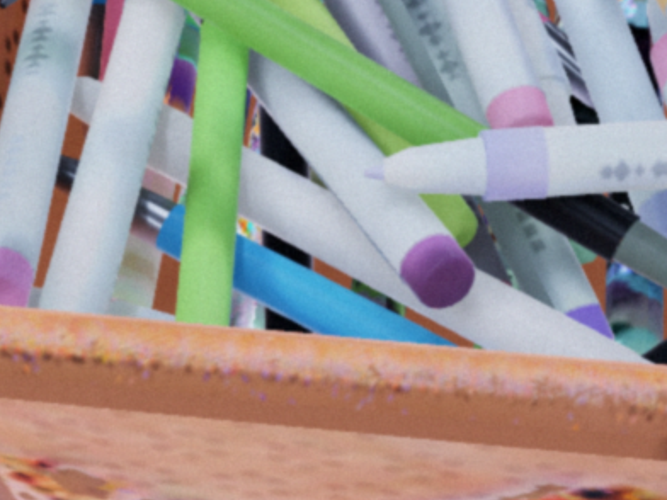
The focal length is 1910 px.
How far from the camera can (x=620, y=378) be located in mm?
211

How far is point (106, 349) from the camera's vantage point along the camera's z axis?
8.41 inches

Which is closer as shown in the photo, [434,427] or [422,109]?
[434,427]

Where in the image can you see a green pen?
[412, 116]

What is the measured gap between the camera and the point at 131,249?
0.33 m

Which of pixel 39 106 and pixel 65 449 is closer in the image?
pixel 65 449

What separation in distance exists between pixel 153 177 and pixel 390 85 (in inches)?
2.07

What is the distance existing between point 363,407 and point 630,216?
0.10m

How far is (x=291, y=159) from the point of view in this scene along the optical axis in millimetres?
333

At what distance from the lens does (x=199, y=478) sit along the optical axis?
26.2 centimetres

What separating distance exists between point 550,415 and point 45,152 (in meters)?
0.12

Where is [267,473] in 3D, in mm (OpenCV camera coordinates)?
(-9, 30, 257)

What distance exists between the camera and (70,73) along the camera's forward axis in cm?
32.5

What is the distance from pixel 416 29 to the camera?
33.3 cm

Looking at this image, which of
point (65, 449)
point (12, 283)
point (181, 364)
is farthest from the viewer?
point (12, 283)

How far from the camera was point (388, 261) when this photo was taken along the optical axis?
297mm

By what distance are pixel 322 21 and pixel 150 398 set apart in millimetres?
138

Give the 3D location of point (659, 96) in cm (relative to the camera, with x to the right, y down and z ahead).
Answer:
(6.0, -2.8, 35.6)
